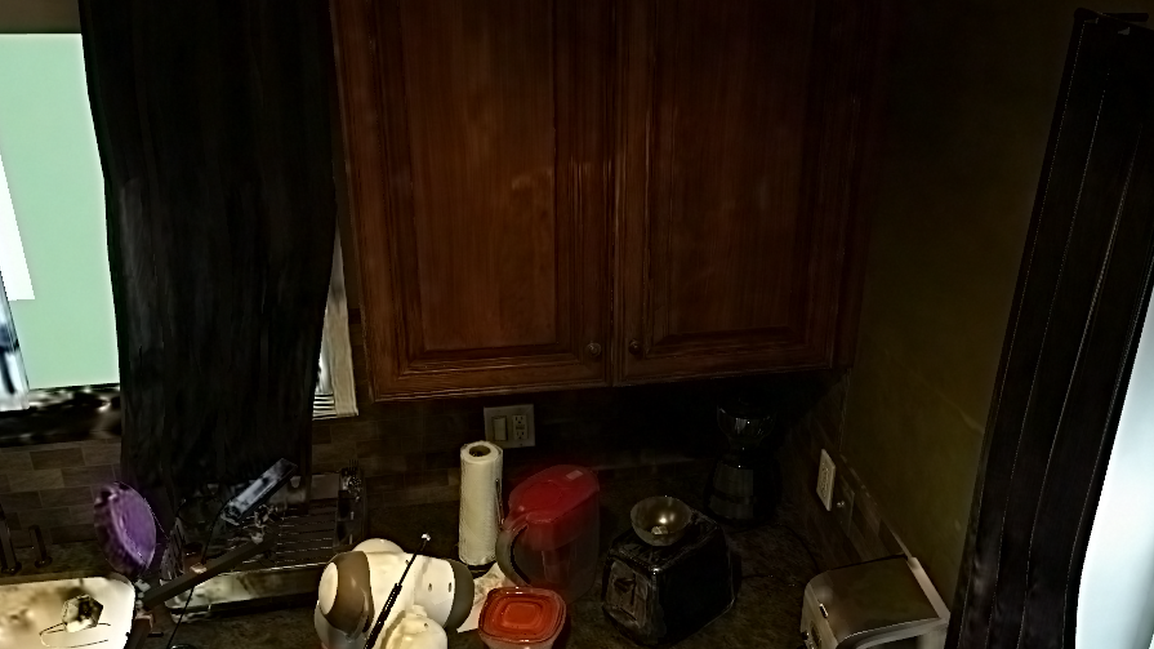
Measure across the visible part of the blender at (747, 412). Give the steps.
Physical span ≈ 14.6 cm
Opposite edges: (747, 387), (747, 449)
Span in pixels = 449 - 387 = 62 px
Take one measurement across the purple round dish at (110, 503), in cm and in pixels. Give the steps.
Physical span ≈ 19.2 cm
Opposite edges: (113, 481), (137, 576)
Span in pixels = √((137 - 113)² + (576 - 481)²) = 98 px
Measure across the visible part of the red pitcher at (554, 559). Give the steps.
Physical span ≈ 20.8 cm
Opposite edges: (506, 577), (599, 543)
Span in pixels = √((599 - 506)² + (577 - 543)²) = 99 px
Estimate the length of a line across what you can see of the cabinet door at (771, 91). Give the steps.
Physical span ≈ 44.7 cm
Opposite edges: (615, 90), (861, 93)
Span in pixels = √((861 - 615)² + (93 - 90)²) = 246 px
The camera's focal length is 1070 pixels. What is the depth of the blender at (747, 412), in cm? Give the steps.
Depth = focal length × physical span / span in pixels = 1070 × 14.6 / 62 = 252.0 cm
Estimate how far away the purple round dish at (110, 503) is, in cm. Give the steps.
Depth = focal length × physical span / span in pixels = 1070 × 19.2 / 98 = 209.6 cm
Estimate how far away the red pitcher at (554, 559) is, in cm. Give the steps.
Depth = focal length × physical span / span in pixels = 1070 × 20.8 / 99 = 224.8 cm
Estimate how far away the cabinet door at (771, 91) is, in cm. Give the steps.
Depth = focal length × physical span / span in pixels = 1070 × 44.7 / 246 = 194.4 cm
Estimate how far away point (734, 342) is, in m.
2.08
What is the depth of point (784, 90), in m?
1.88
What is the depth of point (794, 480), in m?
2.57
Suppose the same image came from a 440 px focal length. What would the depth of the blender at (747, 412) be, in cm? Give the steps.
Depth = focal length × physical span / span in pixels = 440 × 14.6 / 62 = 103.6 cm
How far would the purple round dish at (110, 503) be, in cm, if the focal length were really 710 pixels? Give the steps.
Depth = focal length × physical span / span in pixels = 710 × 19.2 / 98 = 139.1 cm
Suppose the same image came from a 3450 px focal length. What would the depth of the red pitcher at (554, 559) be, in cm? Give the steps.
Depth = focal length × physical span / span in pixels = 3450 × 20.8 / 99 = 724.8 cm
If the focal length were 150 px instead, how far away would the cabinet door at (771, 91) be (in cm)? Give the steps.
Depth = focal length × physical span / span in pixels = 150 × 44.7 / 246 = 27.3 cm
